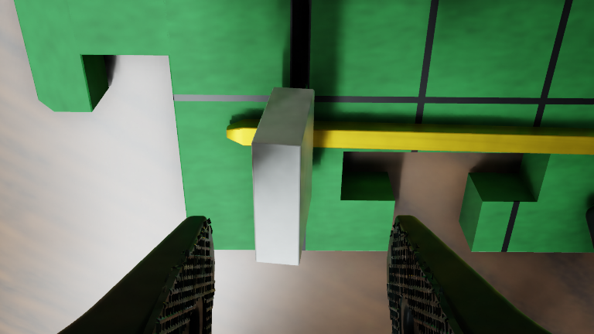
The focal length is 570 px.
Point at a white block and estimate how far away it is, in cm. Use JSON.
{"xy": [281, 219], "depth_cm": 10.8}
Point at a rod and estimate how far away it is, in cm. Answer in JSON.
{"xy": [418, 141], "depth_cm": 13.0}
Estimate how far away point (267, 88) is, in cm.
12.9
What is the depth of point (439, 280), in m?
0.067
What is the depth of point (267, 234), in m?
0.111
